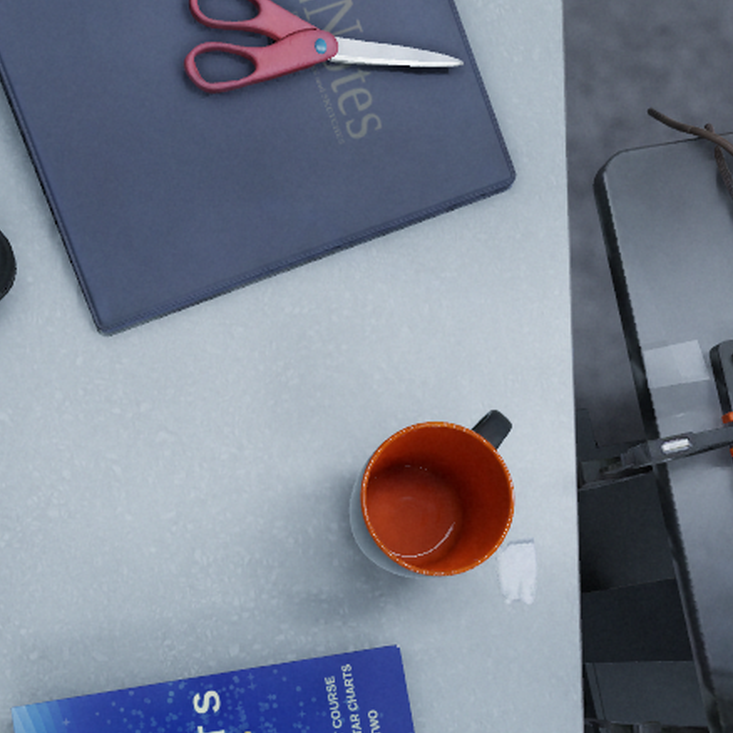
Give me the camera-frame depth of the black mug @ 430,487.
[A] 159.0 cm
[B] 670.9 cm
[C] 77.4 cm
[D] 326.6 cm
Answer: C
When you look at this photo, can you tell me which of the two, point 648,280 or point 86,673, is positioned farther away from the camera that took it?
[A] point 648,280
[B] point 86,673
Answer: A
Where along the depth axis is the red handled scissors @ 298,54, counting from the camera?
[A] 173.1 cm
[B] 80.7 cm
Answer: B
